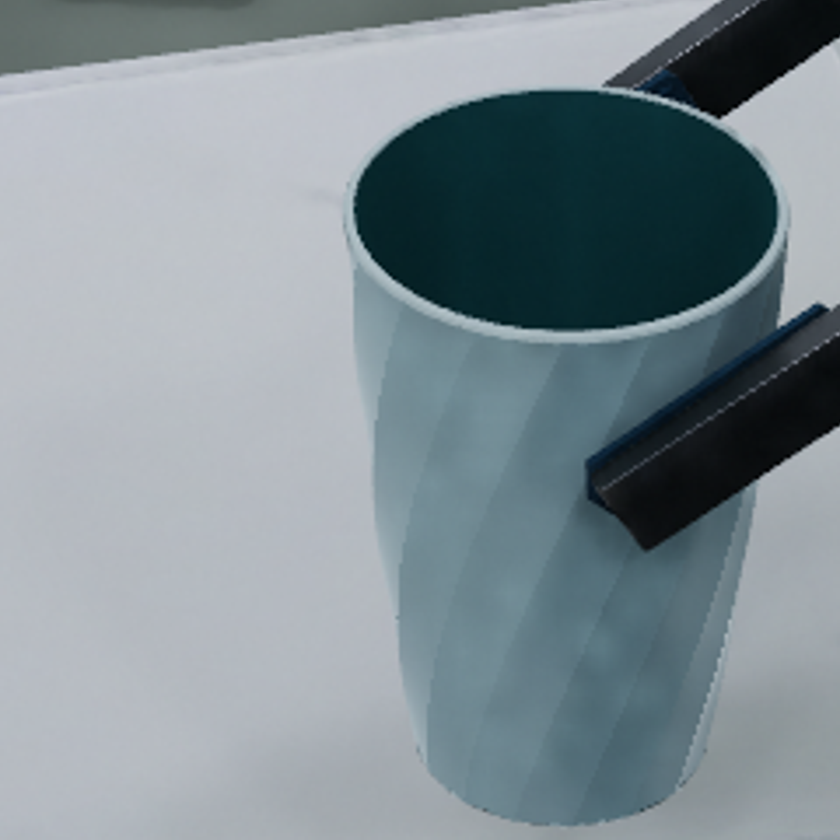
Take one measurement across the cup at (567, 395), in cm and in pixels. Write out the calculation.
True size ≈ 14.4 cm
Edge pixels: (567, 84), (567, 825)
Apparent size = 825 − 84 = 741 px
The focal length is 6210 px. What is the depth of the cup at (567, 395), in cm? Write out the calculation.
Distance = focal length × true size ÷ apparent size = 6210 × 14.4 ÷ 741 = 120.7 cm
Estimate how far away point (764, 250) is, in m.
1.180
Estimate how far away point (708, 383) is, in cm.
114.3
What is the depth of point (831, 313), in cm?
113.9
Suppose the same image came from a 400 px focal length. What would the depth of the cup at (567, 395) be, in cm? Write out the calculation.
Distance = focal length × true size ÷ apparent size = 400 × 14.4 ÷ 741 = 7.8 cm
